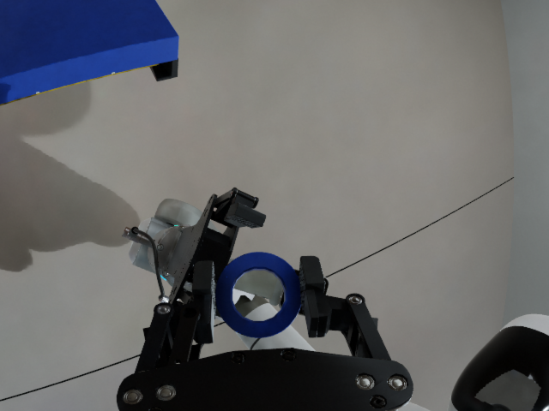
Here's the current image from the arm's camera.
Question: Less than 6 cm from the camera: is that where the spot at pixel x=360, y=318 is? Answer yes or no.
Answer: No

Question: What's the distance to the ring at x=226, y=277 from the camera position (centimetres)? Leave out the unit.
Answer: 17.7

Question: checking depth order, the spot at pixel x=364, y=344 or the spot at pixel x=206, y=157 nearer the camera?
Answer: spot at pixel x=364, y=344

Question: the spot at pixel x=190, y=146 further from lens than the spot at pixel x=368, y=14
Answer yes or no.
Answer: No

